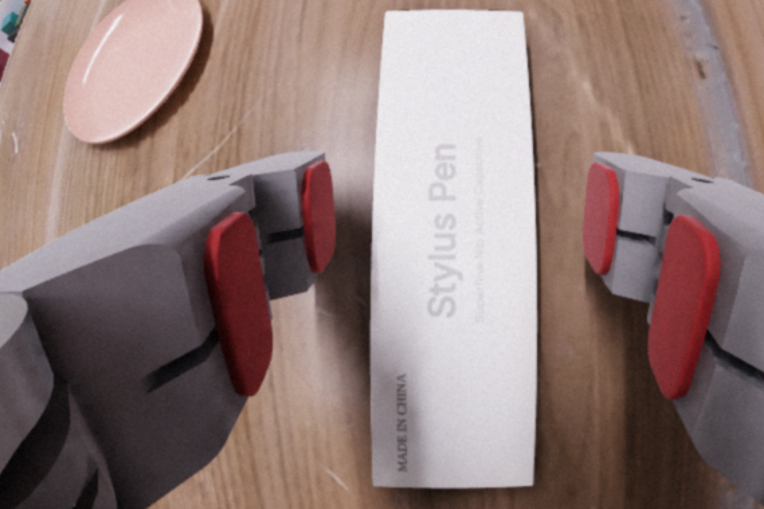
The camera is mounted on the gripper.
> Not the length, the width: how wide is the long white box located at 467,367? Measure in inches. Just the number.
2
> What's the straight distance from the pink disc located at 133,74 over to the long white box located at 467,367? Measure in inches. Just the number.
9
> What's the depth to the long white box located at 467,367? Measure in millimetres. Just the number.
153
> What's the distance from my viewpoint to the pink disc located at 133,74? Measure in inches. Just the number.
7
